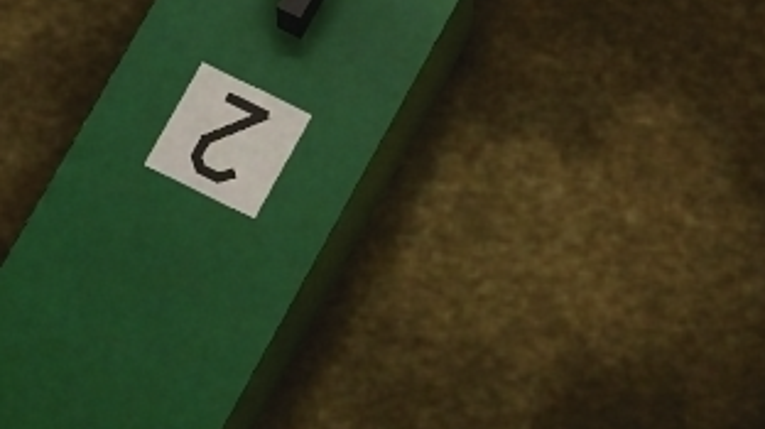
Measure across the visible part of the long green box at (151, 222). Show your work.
Physical size: about 9.9 cm
Opposite edges: (56, 170), (317, 313)
Size in the image = sqrt((317 - 56)^2 + (313 - 170)^2) = 298 px
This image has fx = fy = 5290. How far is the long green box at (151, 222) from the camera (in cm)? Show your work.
Depth = focal length * physical size / size in the image = 5290 * 9.9 / 298 = 175.7 cm
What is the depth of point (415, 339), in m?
1.749
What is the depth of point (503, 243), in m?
1.764
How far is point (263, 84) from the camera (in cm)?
171.7
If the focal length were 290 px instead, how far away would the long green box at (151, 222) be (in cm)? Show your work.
Depth = focal length * physical size / size in the image = 290 * 9.9 / 298 = 9.6 cm
